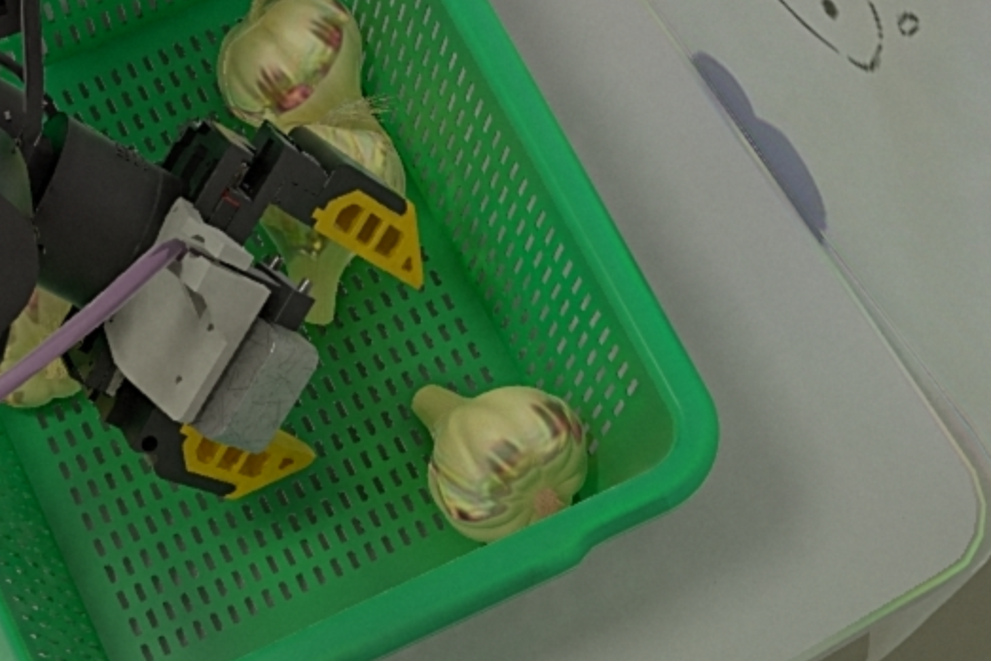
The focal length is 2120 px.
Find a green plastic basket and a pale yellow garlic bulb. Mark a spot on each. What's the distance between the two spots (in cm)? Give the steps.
Green plastic basket: at (334, 629), depth ≈ 72.5 cm
Pale yellow garlic bulb: at (503, 440), depth ≈ 79.1 cm
Offset in the image plane ≈ 9.1 cm
Depth offset = 79.1 − 72.5 = 6.6 cm
Distance = √(offset in the image plane² + depth offset²) = √(9.1² + 6.6²) = 11.2 cm
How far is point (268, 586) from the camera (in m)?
0.838
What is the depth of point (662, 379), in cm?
75.4
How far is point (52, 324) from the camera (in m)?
0.814
